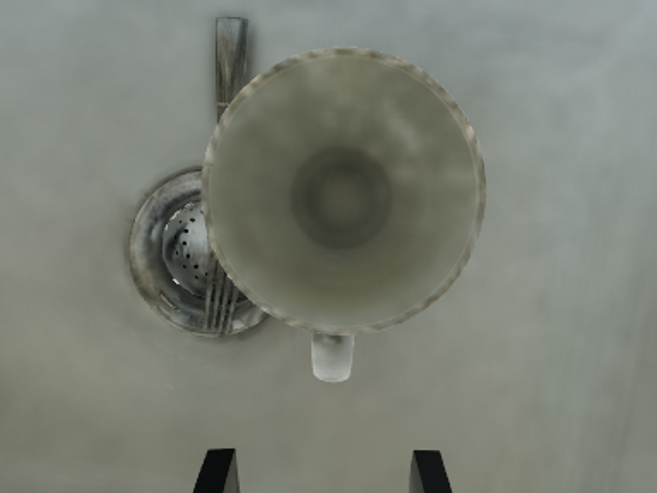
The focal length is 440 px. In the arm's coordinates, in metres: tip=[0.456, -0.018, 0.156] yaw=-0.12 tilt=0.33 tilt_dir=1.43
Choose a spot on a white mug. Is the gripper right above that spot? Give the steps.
White mug: pixel (307, 166)
Where the gripper would land: (323, 373)
Error right in the picture ≈ -0.011 m
Error up in the picture ≈ 0.097 m
Picture right, in the arm's axes = (cos(yaw), sin(yaw)) = (cos(-0.12), sin(-0.12)) = (0.993, -0.120)
Picture up, in the arm's axes = (-sin(yaw), cos(yaw)) = (0.120, 0.993)
Move = error right * picture right + error up * picture up = -0.011 * (0.993, -0.120) + 0.097 * (0.120, 0.993) = (0.001, 0.098) m
Goal = tip + move = (0.456, -0.018) + (0.001, 0.098) = (0.457, 0.080) m
Length of the move = sqrt(0.001^2 + 0.098^2) = 0.098 m
Lined up (within 0.02 m)? 0.098 >= 0.02, so no
